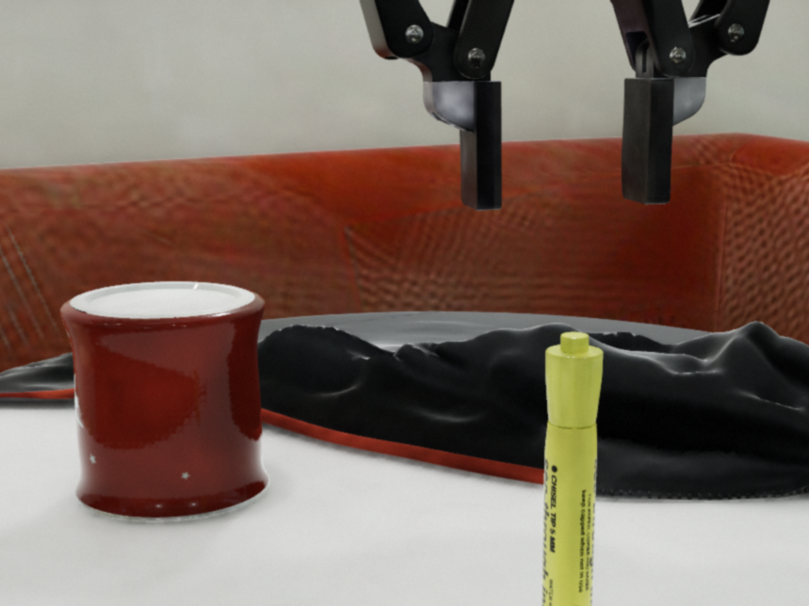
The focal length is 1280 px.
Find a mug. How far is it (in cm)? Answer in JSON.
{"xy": [149, 416], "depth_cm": 56.2}
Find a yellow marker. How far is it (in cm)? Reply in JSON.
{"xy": [569, 447], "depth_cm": 40.9}
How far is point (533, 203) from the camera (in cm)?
157.6
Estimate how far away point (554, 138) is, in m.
1.713
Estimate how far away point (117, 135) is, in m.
1.462
